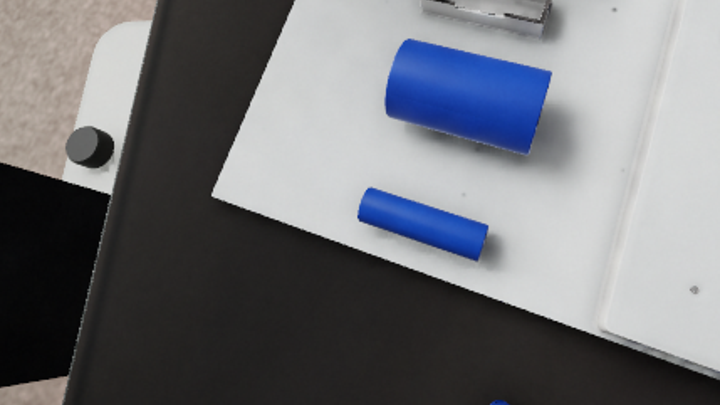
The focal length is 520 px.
[request] Edge to edge, how wide is the large blue cylinder at pixel (477, 106)? A rough figure will do. Tell me briefly.
[reply] The breadth of the large blue cylinder at pixel (477, 106) is about 3 centimeters.
[request] Looking at this photo, what's the depth of the thin blue cylinder at pixel (410, 226)? A rough figure will do. Tell me briefly.
[reply] The thin blue cylinder at pixel (410, 226) appears at a camera distance of 20 centimeters.
[request] How far into the scene is the large blue cylinder at pixel (477, 106), counting from the camera? A rough figure will do. Tell me briefly.
[reply] The camera is separated from the large blue cylinder at pixel (477, 106) by 19 centimeters.
